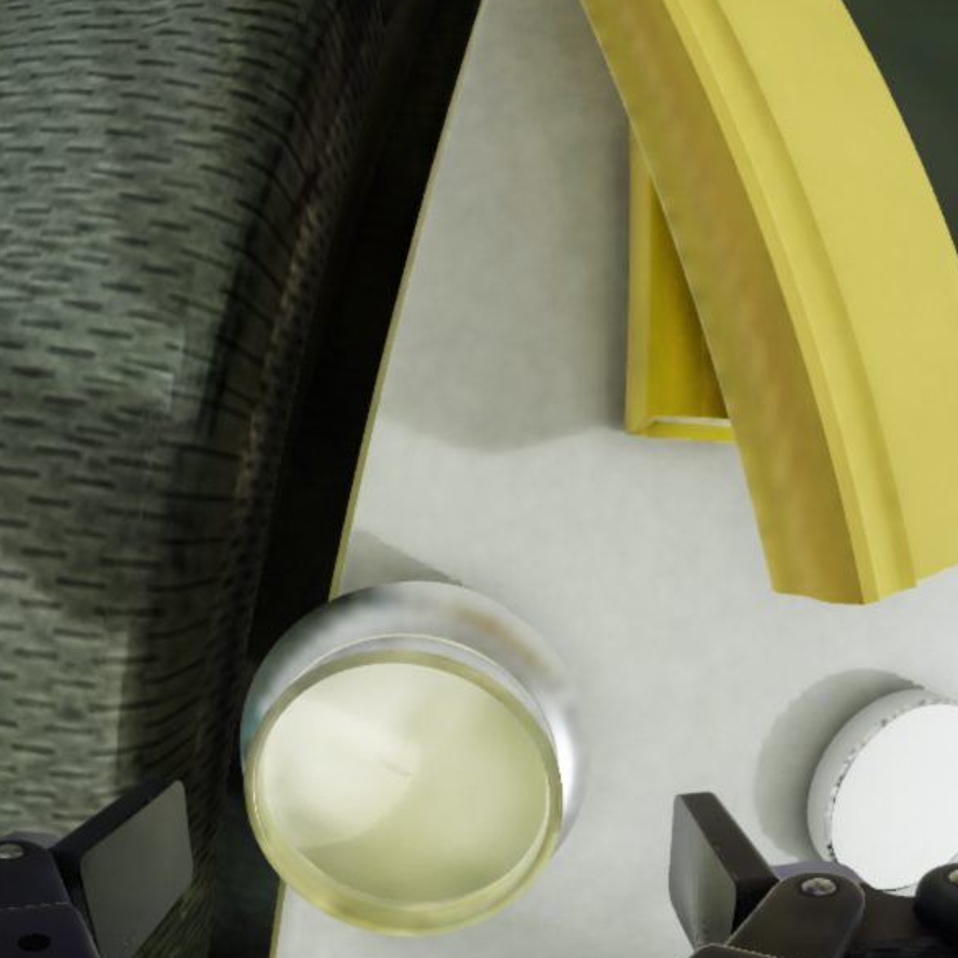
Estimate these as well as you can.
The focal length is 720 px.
**what sideways move puts the gripper in line with the round container at [401, 795]? [centimeters]**
left 0.7

**need to line the fingers up with point [608, 103], which way, left or right?**
right

**Align with point [509, 195]: left or right?**
right

